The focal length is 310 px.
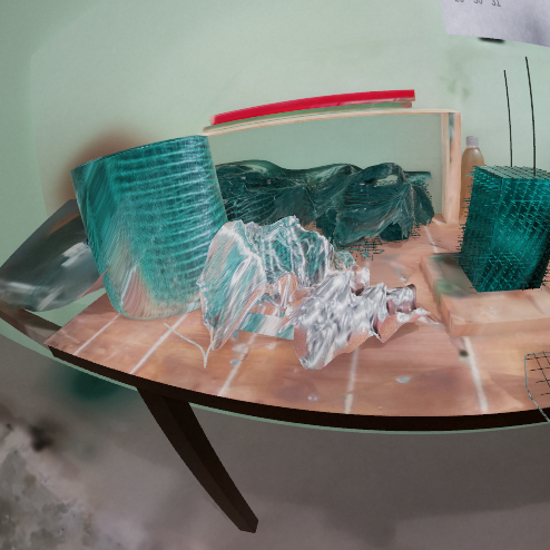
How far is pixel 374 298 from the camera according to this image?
0.965 feet

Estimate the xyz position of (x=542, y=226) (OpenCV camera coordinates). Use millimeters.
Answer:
(288, -48, 247)

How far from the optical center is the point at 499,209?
0.837 feet

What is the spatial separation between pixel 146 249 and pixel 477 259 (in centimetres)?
37.9

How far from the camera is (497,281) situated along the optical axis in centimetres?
28.2

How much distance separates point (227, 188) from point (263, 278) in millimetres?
290

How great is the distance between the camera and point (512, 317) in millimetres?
255

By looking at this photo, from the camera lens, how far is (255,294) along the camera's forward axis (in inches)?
12.44

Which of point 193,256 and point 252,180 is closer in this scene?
point 193,256

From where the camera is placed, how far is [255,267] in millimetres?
327

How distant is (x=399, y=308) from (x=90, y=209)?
363mm

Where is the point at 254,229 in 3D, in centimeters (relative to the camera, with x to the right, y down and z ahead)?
(-2.7, -5.8, 39.9)

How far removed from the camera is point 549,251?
10.13 inches

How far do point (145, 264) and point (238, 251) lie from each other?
11.4cm

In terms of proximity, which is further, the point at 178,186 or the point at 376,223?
the point at 376,223

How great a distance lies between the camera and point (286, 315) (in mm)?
295

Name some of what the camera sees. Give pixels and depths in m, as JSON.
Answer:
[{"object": "wooden block", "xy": [461, 302], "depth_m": 0.300}]

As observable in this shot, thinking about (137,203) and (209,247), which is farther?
(209,247)
